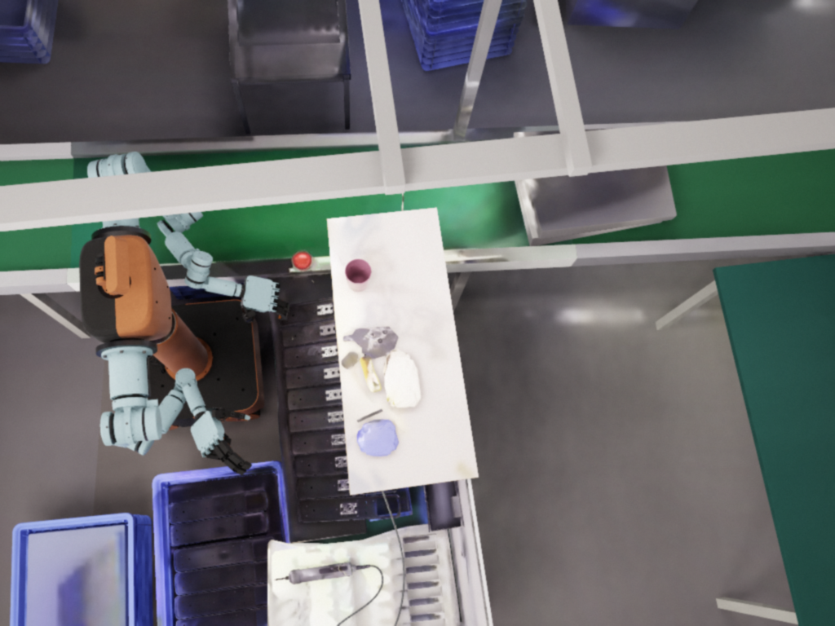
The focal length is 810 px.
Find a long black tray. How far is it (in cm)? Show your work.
Pixel: (325, 509)
Endpoints: (297, 511), (376, 507)
Apparent size = √((376 - 297)² + (511 - 507)²) = 79 px
True size ≈ 26.8 cm
Distance from the camera = focal length × true size / apparent size = 810 × 26.8 / 79 = 274.8 cm
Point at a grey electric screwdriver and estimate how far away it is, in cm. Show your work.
Pixel: (314, 575)
Endpoints: (275, 580), (370, 565)
Apparent size = √((370 - 275)² + (580 - 565)²) = 96 px
True size ≈ 29.7 cm
Distance from the camera = focal length × true size / apparent size = 810 × 29.7 / 96 = 250.6 cm
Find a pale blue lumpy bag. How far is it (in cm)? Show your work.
Pixel: (373, 432)
Endpoints: (357, 437), (397, 437)
Apparent size = 397 - 357 = 40 px
True size ≈ 10.9 cm
Distance from the camera = focal length × true size / apparent size = 810 × 10.9 / 40 = 220.7 cm
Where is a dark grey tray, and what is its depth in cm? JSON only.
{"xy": [230, 549], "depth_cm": 280.0}
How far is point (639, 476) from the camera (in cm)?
355.5
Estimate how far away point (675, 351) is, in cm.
371.7
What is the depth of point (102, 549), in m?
3.06
